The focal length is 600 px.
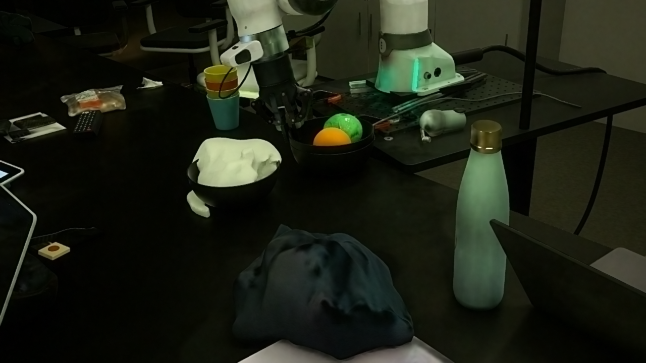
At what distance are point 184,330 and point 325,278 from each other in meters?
0.22

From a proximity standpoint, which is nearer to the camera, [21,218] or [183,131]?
[21,218]

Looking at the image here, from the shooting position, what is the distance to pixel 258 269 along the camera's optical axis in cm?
79.9

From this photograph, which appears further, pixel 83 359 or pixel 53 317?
pixel 53 317

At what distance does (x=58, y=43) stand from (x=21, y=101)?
824 millimetres

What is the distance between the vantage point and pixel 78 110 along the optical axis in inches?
62.67

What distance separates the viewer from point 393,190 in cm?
113.4

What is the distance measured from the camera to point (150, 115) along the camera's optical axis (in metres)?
1.59

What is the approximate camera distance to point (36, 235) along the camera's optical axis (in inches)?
41.09

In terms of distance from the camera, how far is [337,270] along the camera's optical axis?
0.72 metres

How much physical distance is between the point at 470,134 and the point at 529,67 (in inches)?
7.12

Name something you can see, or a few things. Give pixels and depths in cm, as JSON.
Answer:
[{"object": "open laptop", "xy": [609, 286], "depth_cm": 57.1}, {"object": "black bowl", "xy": [215, 197], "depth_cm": 104.7}, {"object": "mint green bottle", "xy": [471, 252], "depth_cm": 76.1}, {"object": "pale rounded gadget", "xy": [449, 120], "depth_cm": 129.5}, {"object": "dark blue cloth", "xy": [309, 269], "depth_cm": 71.6}]

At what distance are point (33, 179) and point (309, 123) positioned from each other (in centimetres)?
58.6

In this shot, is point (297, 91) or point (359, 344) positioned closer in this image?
point (359, 344)

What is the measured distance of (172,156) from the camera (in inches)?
52.59

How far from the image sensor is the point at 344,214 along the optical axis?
1.06 metres

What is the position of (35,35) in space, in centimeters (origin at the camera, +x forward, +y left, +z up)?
(266.4, 126.7, 64.7)

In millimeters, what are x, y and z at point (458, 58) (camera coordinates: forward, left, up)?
(1521, -340, 310)
